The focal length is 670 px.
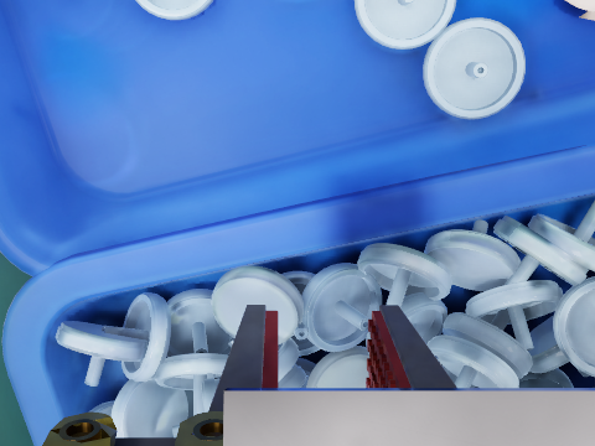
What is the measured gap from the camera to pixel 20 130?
8.94 inches

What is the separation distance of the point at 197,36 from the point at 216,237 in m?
0.07

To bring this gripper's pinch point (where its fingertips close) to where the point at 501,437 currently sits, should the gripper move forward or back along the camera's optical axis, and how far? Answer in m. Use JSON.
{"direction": "back", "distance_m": 0.129}

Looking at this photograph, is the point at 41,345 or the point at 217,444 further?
the point at 41,345

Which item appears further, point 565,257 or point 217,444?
point 565,257

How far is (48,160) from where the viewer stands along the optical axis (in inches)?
9.23

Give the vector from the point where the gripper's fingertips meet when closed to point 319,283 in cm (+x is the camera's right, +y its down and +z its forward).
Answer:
(0.1, -1.2, 6.4)

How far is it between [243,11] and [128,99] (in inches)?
1.97

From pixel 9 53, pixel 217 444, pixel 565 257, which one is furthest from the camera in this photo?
pixel 9 53

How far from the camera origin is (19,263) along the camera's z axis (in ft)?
0.73

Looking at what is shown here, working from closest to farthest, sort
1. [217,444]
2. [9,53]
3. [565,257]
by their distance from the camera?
1. [217,444]
2. [565,257]
3. [9,53]

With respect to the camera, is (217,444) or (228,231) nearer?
(217,444)

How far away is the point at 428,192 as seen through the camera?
8.21 inches

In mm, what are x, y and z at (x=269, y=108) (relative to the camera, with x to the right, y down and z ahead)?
(-10, -39, 229)

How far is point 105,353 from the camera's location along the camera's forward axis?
0.22m

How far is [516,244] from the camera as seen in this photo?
0.21 m

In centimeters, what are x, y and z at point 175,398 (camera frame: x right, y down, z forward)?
(-4.5, 6.5, 24.7)

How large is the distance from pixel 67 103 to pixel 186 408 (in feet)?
0.39

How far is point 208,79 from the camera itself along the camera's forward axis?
0.23 m

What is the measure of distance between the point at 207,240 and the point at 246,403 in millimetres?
184

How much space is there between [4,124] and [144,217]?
56mm

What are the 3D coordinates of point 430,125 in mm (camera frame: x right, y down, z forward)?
(45, -33, 227)

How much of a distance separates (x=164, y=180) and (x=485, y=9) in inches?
4.81

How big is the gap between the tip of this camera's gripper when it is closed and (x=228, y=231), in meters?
0.07

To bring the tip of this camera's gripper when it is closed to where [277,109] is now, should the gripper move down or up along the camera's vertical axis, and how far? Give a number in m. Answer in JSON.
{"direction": "up", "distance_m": 0.071}

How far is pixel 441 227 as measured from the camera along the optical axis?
23.7 centimetres

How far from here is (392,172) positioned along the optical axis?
217 mm
